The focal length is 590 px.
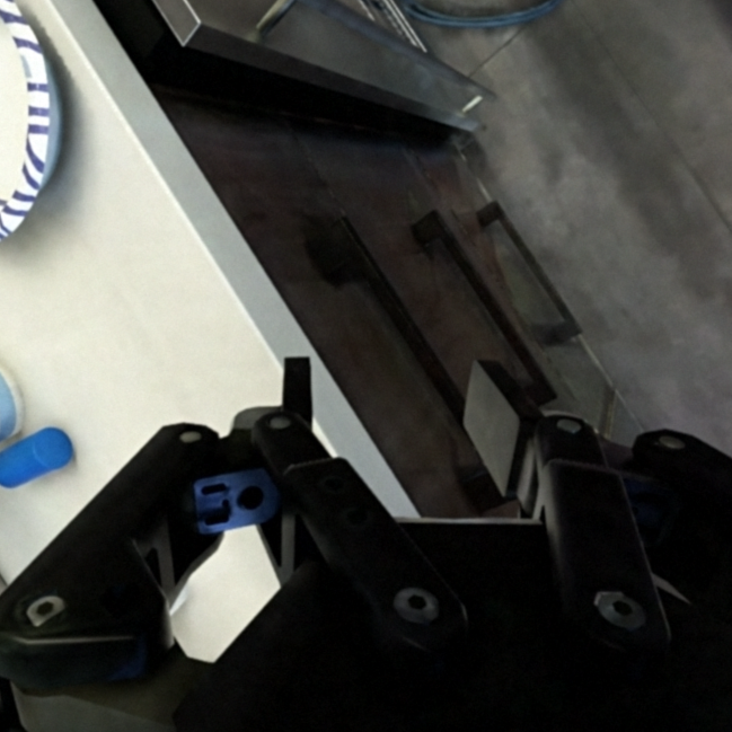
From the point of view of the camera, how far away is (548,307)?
90.9cm

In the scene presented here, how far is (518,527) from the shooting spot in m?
0.104

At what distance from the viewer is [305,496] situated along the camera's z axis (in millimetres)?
94

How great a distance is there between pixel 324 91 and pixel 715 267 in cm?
72.8

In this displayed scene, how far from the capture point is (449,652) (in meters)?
0.071

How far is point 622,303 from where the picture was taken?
105.3 centimetres

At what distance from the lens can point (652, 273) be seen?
3.366ft

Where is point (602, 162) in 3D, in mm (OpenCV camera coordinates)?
(361, -318, 1011)

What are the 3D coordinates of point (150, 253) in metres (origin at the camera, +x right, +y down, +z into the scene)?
(-0.123, -0.062, 0.317)

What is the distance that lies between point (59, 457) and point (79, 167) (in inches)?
7.39

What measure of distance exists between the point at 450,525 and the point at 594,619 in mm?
30

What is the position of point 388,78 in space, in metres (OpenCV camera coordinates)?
(0.016, -0.293, 0.625)

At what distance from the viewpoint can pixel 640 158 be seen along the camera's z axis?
0.992 meters

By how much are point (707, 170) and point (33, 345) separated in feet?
3.186

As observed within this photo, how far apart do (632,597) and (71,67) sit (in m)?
0.354

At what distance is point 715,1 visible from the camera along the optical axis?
0.914 metres

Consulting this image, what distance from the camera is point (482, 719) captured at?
6.9 centimetres

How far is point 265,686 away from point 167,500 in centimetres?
4.1
